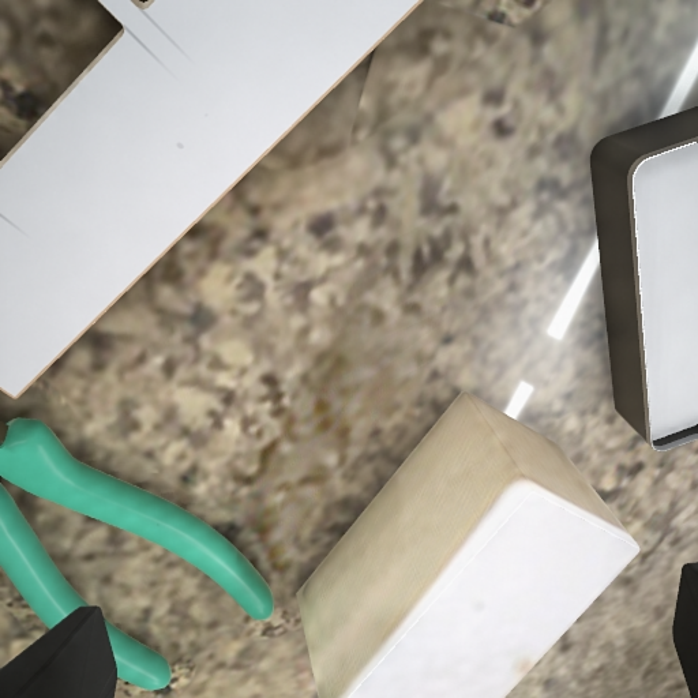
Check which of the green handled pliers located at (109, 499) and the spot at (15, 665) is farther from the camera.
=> The green handled pliers located at (109, 499)
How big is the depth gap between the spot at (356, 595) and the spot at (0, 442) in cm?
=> 3.7 cm
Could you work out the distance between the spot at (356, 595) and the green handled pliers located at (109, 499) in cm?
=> 8.5 cm
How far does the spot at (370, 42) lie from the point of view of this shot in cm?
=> 18.2 cm
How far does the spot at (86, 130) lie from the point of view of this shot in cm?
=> 17.7 cm
